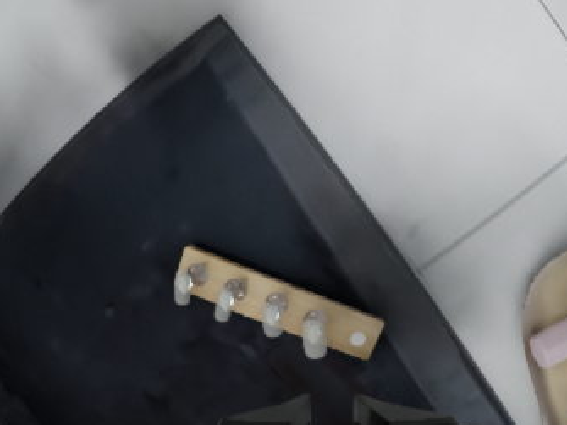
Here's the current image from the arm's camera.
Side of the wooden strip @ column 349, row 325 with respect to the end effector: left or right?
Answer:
To reach the wooden strip @ column 349, row 325, the hand has to go right.
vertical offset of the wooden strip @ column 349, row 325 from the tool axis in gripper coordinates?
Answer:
The TCP, moving up or down in the gripper's own frame to center on the wooden strip @ column 349, row 325, needs to go 2.0 cm up.
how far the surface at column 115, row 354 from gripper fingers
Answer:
The gap from the gripper tips to the surface at column 115, row 354 is around 14.6 cm.
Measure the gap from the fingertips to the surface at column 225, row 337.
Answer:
The surface at column 225, row 337 lies roughly 8.6 cm from the fingertips.
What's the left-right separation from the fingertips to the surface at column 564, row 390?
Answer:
The off-center distance of the surface at column 564, row 390 from the gripper centerline is 15.4 cm right.
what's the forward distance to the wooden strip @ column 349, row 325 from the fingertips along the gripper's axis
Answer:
Depth-wise, along the approach, the wooden strip @ column 349, row 325 lies in front of the fingers by 5.3 cm.
